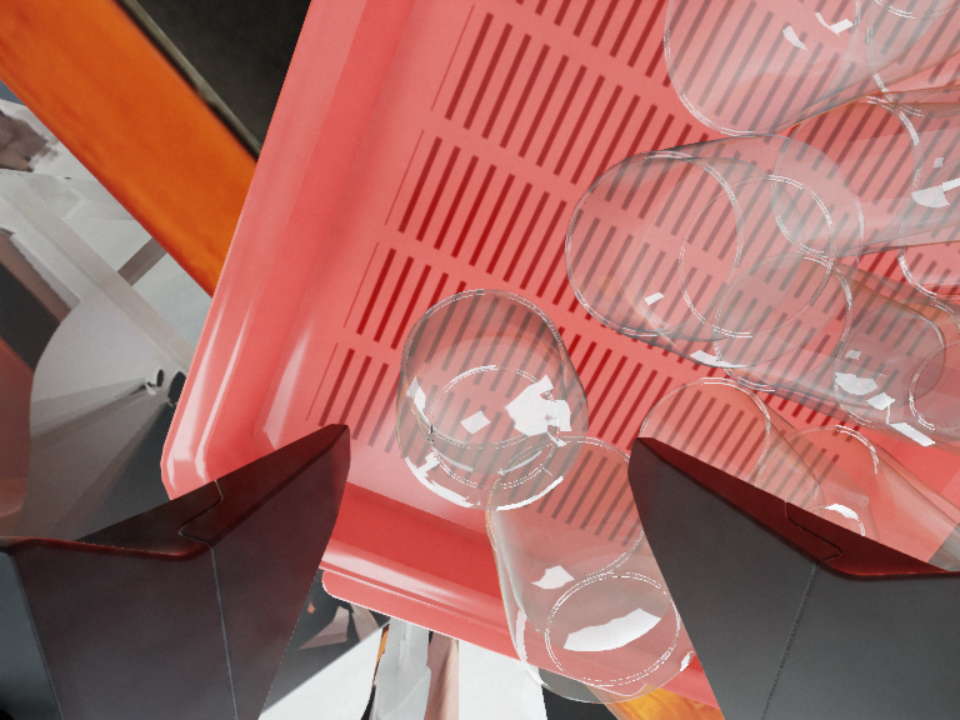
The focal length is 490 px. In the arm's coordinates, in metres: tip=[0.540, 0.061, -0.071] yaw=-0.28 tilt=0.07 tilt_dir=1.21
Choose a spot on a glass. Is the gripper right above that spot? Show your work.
Glass: at (465, 419)
Where the gripper would land: (490, 442)
Gap right in the image ≈ -0.006 m
Gap up in the image ≈ 0.006 m
Image right, in the arm's axes = (cos(yaw), sin(yaw)) = (cos(-0.28), sin(-0.28)) = (0.961, -0.276)
Image up, in the arm's axes = (-sin(yaw), cos(yaw)) = (0.276, 0.961)
Move = gap right · image right + gap up · image up = -0.006 · (0.961, -0.276) + 0.006 · (0.276, 0.961) = (-0.004, 0.007) m
New position = tip + move = (0.540, 0.061) + (-0.004, 0.007) = (0.536, 0.068) m
Length of the move = √((-0.004)² + 0.007²) = 0.008 m
Lined up (within 0.02 m)? 0.008 < 0.02, so yes
